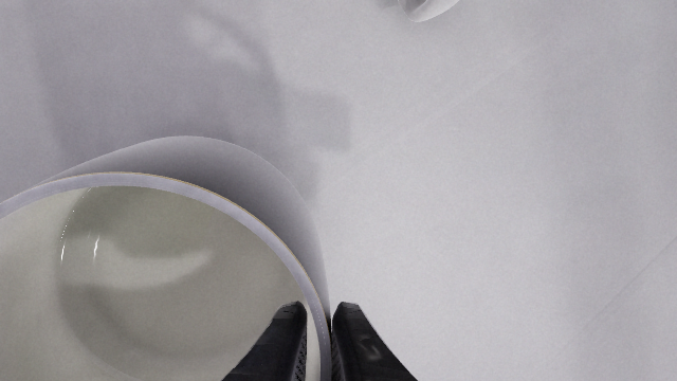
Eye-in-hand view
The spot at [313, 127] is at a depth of 22 centimeters.
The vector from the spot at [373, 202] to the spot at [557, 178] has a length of 9 centimeters.
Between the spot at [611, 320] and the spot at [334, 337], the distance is 20 centimeters.
